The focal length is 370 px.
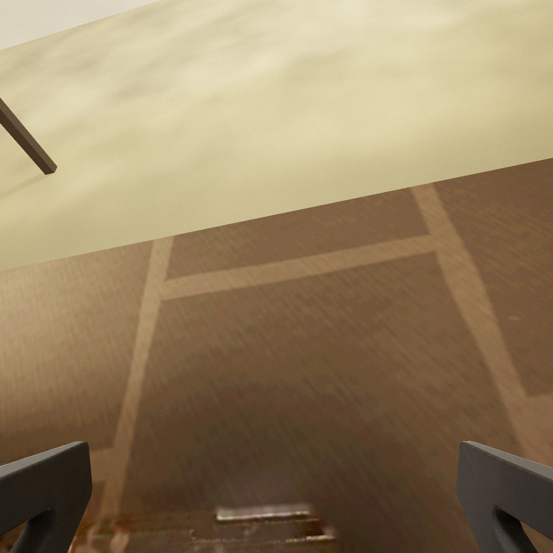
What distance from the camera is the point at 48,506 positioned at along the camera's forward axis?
7.4 centimetres

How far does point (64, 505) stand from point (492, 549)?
0.09 m

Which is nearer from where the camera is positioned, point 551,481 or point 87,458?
point 551,481

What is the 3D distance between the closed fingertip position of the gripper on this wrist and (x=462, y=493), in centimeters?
4.5

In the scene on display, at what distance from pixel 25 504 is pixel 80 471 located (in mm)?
19

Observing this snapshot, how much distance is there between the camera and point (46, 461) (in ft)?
0.24

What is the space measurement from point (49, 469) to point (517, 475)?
3.53 inches

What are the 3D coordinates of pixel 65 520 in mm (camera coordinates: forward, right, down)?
(80, -45, 52)

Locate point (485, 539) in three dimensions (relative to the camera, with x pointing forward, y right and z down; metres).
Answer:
(0.079, 0.044, 0.055)

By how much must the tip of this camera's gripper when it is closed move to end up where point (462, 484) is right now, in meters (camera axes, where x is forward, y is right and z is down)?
(-0.002, 0.045, 0.003)

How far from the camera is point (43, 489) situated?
7.2 cm

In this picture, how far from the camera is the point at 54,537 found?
0.08 meters

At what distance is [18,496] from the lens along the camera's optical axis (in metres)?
0.07

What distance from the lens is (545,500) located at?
0.06 meters

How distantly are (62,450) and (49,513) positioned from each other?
0.01 metres

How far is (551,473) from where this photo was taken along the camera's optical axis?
0.210ft

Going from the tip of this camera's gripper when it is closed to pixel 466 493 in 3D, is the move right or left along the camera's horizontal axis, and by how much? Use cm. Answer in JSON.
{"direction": "right", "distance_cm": 4.5}

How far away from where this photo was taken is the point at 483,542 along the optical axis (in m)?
0.08

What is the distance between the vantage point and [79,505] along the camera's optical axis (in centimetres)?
8.6

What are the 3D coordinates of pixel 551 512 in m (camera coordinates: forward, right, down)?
(0.061, 0.045, 0.038)

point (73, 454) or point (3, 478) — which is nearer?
point (3, 478)
